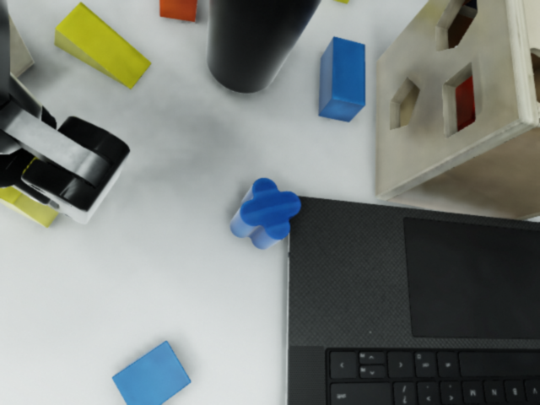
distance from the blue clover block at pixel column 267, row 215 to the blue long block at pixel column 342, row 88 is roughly 0.131 m
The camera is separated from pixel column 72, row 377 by 0.232 m.
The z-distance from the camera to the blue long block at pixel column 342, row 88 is 0.306 m.
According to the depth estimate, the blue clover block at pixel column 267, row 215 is 0.248 m from the camera.
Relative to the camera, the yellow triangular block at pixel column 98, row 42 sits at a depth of 0.278 m.
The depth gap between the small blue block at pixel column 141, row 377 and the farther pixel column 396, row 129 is 0.082 m.
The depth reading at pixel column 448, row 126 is 0.249 m.
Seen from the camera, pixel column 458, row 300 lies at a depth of 0.300 m.
